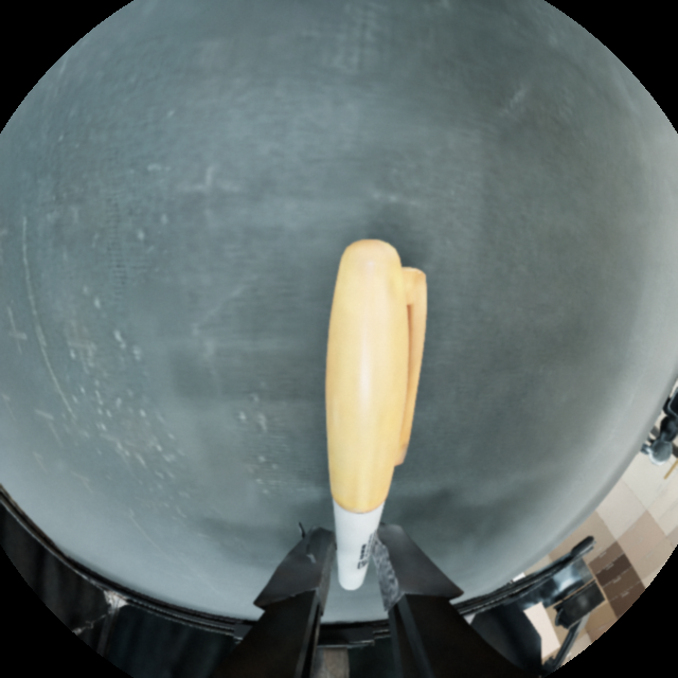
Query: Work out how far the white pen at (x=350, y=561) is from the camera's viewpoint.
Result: 6.6 cm
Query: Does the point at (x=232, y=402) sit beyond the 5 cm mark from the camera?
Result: Yes
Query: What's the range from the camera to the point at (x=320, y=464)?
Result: 8.1 cm
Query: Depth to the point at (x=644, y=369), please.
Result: 8.5 cm
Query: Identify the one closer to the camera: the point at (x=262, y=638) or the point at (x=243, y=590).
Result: The point at (x=262, y=638)
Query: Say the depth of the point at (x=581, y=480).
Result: 12.0 cm
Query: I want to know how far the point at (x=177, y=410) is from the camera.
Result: 7.0 cm
